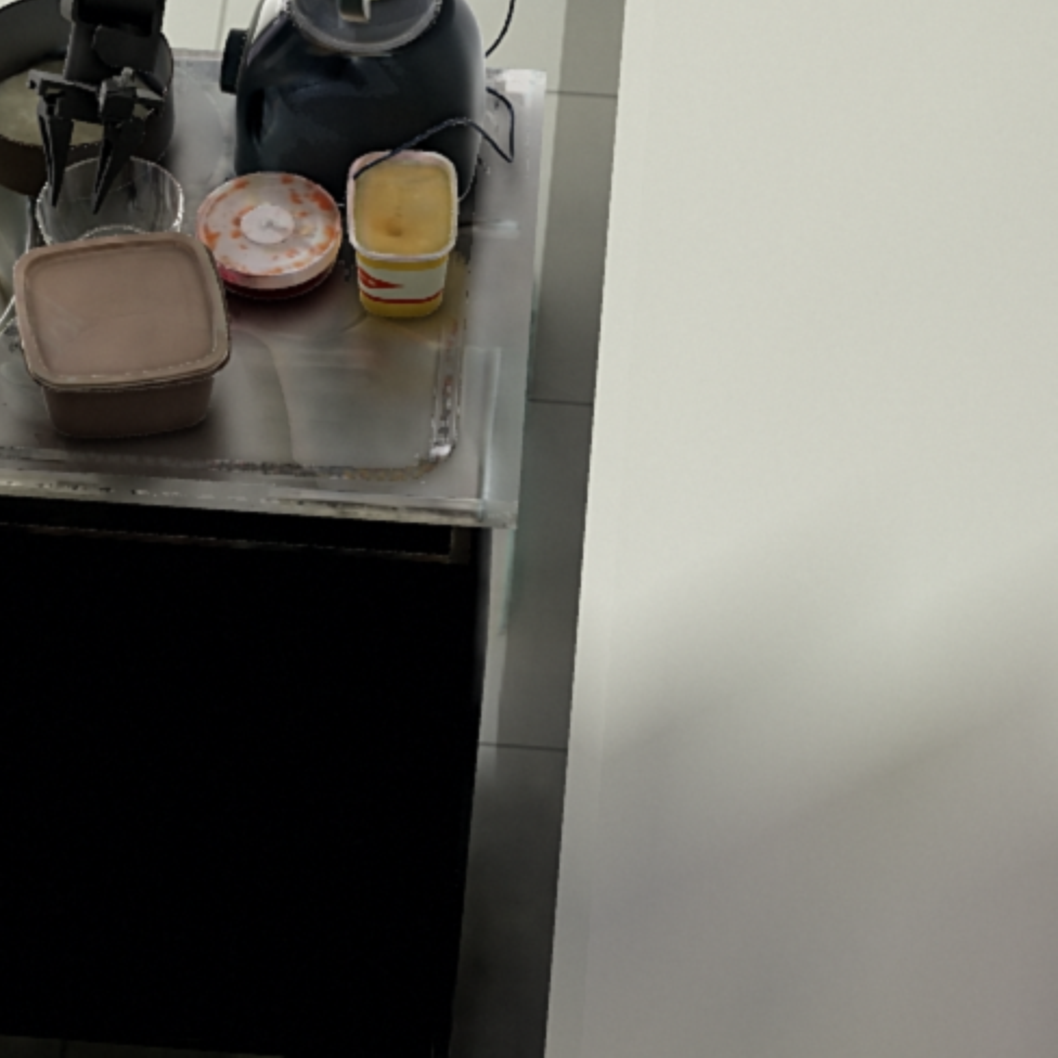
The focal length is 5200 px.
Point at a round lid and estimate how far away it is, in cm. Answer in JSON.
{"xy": [285, 259], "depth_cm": 428.9}
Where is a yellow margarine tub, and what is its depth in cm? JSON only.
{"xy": [391, 200], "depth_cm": 427.7}
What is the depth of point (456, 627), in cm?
420.9
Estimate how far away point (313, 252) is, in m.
4.29
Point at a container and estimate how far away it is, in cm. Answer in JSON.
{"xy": [113, 415], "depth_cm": 416.8}
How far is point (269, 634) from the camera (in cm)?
423.7
